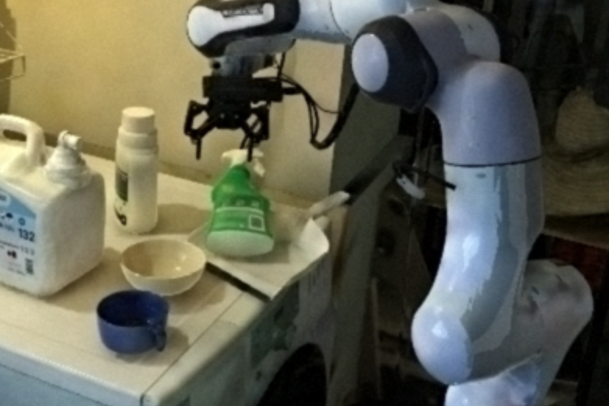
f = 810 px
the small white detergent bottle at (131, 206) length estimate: 0.19 m
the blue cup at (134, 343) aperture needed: 0.10 m
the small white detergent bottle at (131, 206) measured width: 0.08 m
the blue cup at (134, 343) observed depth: 1.17 m
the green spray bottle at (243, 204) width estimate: 0.10 m
